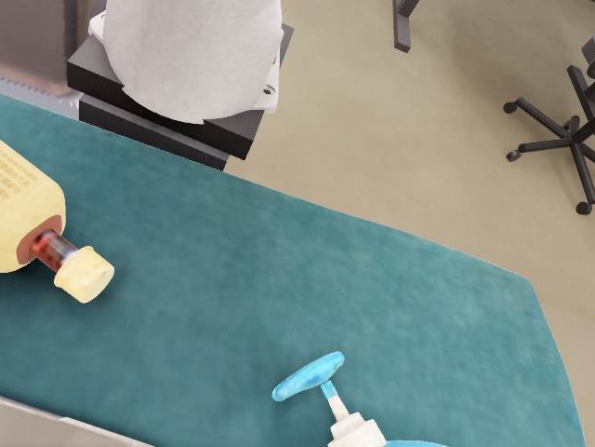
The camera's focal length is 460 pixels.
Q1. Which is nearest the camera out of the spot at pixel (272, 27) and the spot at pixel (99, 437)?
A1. the spot at pixel (99, 437)

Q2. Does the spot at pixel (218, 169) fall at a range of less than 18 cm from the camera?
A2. no

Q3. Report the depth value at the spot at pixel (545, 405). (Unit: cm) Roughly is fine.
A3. 41 cm

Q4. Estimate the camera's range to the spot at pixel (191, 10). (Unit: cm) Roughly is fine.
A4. 34 cm

